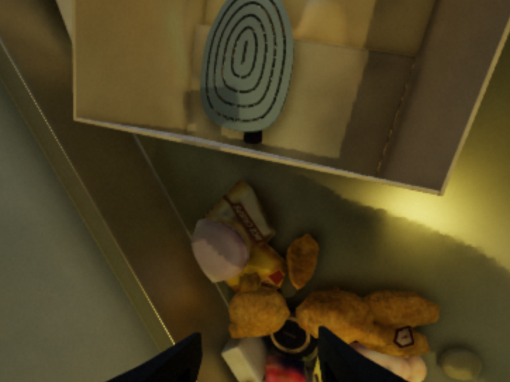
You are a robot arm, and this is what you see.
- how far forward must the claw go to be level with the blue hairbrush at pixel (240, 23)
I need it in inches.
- 5.0 inches
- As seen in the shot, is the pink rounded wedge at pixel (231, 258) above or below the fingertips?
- above
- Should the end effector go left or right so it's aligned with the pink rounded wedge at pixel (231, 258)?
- left
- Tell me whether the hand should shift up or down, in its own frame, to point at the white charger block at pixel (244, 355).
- down
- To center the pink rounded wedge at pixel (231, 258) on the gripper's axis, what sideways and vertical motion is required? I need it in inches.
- left: 1.6 inches; down: 0.5 inches
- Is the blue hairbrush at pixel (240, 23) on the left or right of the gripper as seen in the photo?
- left
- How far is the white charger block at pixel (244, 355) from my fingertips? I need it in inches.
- 7.1 inches
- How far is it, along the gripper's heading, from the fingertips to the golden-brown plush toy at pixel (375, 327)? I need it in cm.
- 12.9 centimetres
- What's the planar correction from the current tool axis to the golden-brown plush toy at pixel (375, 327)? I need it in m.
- right: 0.118 metres; down: 0.089 metres
